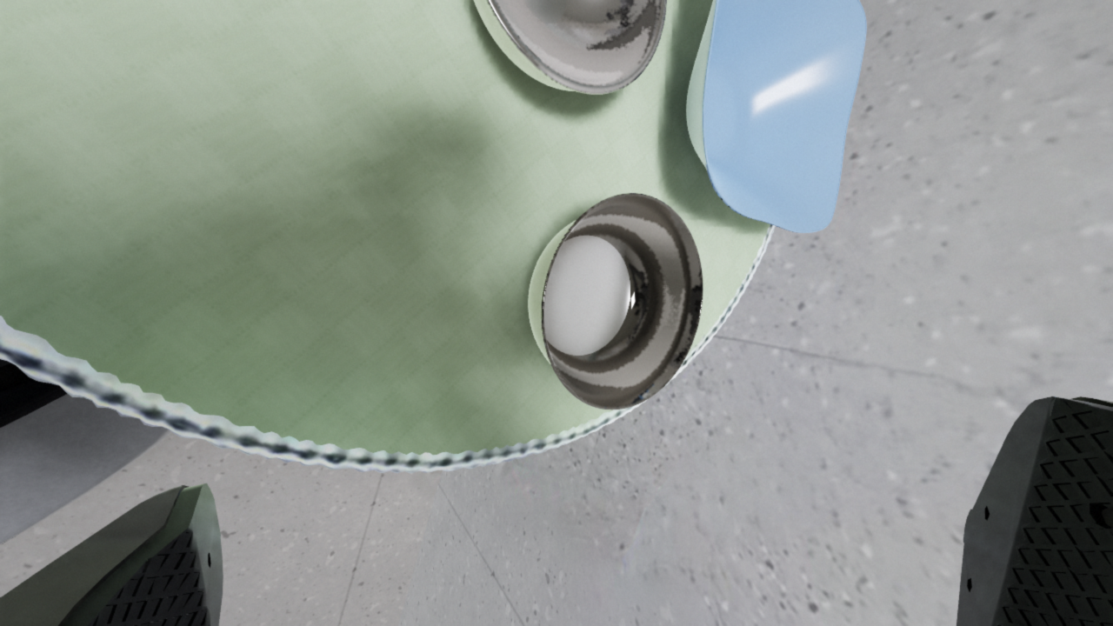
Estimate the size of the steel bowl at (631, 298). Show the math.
True size ≈ 12.3 cm
Opposite edges: (546, 359), (695, 244)
Apparent size = √((695 − 546)² + (359 − 244)²) = 188 px
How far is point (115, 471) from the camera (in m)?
0.606
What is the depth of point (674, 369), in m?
0.264
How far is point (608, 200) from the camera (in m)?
0.211
